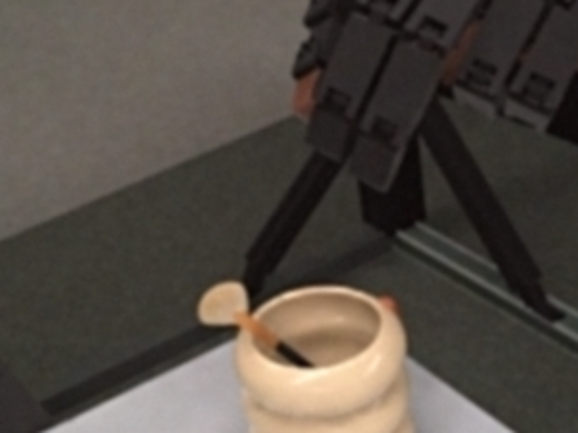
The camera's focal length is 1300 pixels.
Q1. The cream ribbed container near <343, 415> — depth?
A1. Its depth is about 0.77 metres.

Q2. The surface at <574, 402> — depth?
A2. Its depth is about 1.82 metres.

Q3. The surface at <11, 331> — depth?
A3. Its depth is about 2.16 metres.

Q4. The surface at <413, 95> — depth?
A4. Its depth is about 0.68 metres.

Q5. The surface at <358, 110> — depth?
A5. Its depth is about 0.70 metres.

